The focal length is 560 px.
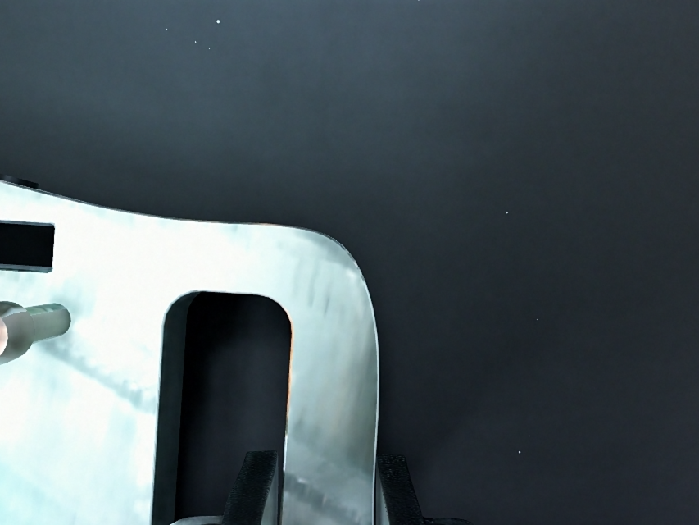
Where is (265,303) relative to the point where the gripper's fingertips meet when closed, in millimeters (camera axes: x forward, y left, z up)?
(18, 18, 44)

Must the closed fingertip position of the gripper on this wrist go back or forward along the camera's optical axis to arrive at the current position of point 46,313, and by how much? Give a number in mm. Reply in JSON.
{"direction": "back", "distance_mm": 24}

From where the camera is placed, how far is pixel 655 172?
0.16 metres

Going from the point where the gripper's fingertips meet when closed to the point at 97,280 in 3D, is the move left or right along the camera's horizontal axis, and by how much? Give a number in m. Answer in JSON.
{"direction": "left", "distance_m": 0.050}

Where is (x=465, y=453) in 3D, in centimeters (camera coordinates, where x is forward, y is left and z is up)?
(15.7, -3.2, -5.3)

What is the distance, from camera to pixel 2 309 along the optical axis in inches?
3.72

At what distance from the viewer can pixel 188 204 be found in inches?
5.87

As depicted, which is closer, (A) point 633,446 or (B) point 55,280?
(B) point 55,280

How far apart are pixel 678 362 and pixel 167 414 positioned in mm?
140

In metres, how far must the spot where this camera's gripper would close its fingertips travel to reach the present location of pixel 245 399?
0.03

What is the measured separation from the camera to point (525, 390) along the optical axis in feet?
0.52

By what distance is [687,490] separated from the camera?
0.16 metres

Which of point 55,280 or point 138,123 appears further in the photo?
point 138,123

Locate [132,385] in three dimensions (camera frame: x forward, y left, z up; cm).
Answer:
(11.9, 4.7, -2.7)

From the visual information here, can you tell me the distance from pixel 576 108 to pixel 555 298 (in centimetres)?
5.3

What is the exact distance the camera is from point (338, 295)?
0.12 metres

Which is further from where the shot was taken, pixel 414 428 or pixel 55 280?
pixel 414 428

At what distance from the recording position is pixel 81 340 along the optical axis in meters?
0.12

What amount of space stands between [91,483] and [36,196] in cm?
6.4

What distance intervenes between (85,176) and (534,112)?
0.12m

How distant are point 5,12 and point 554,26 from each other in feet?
0.49

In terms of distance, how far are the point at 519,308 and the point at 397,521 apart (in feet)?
0.25

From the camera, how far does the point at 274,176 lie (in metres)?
0.15

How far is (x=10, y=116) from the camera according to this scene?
0.474ft

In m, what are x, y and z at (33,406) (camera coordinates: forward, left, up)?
(0.118, 0.069, -0.031)
